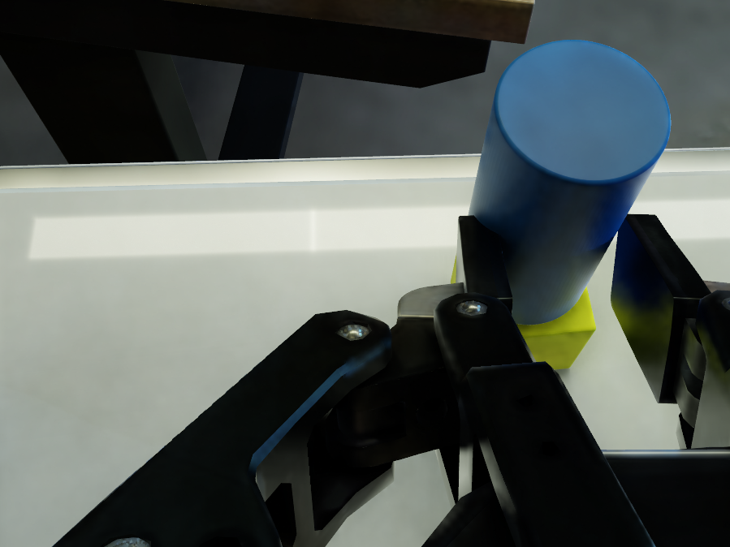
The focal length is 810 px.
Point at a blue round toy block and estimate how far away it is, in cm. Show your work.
Pixel: (555, 109)
Edge pixels: (484, 139), (624, 219)
Apparent size = √((624 − 484)² + (219 − 139)²) = 161 px
Physical size ≈ 2.9 cm
Depth = focal length × physical size / apparent size = 810 × 2.9 / 161 = 14.6 cm
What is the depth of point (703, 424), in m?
0.12
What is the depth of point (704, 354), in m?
0.12
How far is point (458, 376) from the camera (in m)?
0.11
